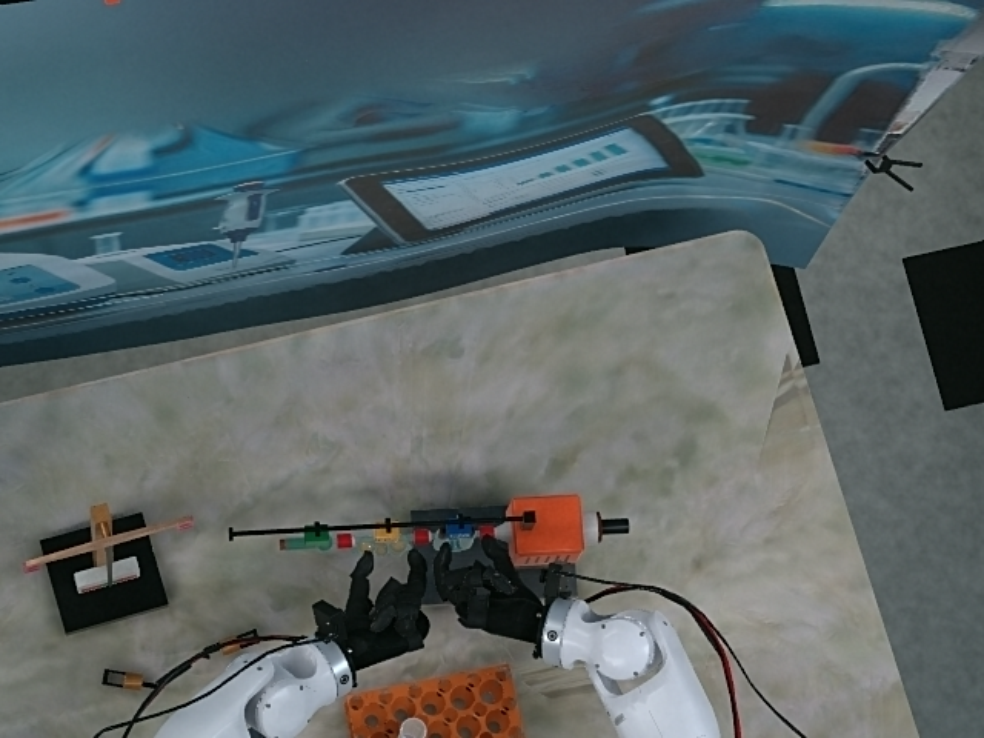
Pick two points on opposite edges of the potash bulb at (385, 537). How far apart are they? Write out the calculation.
Physical size ≈ 9.2 cm
Opposite edges: (352, 537), (428, 537)
Size in the image = 428 − 352 = 76 px
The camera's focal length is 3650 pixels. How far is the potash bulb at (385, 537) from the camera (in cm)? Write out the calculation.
Depth = focal length × physical size / size in the image = 3650 × 9.2 / 76 = 441.8 cm
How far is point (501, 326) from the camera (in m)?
4.605
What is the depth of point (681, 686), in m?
4.163
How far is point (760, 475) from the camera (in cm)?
458.7
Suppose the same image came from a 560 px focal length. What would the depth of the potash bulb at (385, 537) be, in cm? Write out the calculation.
Depth = focal length × physical size / size in the image = 560 × 9.2 / 76 = 67.8 cm
